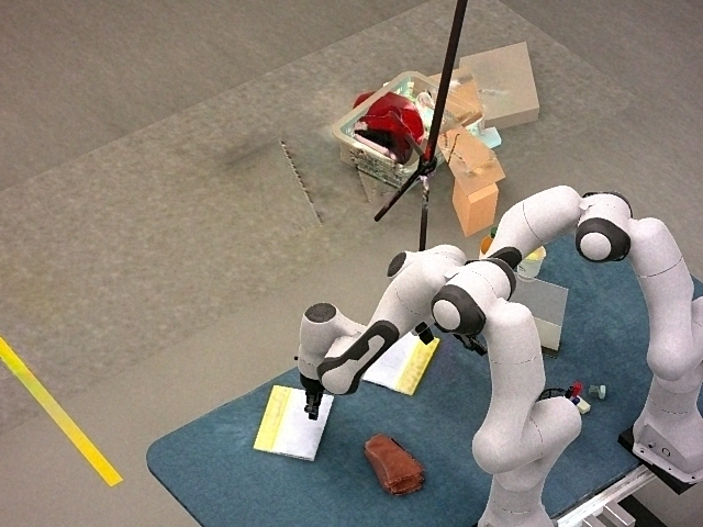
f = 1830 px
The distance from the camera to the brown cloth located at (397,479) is 421 centimetres.
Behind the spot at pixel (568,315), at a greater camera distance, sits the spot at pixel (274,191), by 140 centimetres.
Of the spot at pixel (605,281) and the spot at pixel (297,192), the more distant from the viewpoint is the spot at pixel (297,192).
